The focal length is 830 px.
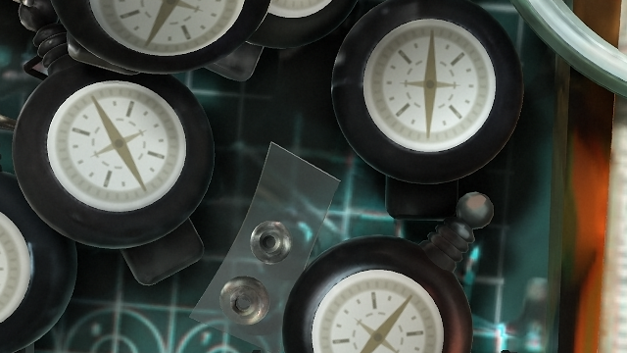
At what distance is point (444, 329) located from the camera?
0.136 metres

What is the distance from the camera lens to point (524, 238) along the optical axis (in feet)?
0.495

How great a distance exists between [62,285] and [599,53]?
95 millimetres

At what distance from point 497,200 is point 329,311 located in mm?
39

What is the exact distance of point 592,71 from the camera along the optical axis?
0.407ft

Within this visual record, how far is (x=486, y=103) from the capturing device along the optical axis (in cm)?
13.5

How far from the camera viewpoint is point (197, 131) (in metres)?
0.142

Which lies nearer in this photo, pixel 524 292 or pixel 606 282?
pixel 606 282

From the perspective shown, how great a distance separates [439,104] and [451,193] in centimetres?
1.8

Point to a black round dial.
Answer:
(341, 352)

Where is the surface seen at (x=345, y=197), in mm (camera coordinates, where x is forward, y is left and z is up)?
(153, -6, -4)

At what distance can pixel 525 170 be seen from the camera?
0.151 meters

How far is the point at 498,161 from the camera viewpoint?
0.151 m

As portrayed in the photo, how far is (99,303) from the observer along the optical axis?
155 millimetres

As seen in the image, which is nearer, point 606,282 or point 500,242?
point 606,282

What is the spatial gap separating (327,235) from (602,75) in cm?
5.7

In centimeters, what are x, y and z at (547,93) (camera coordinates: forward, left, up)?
(15.1, -4.3, 1.5)
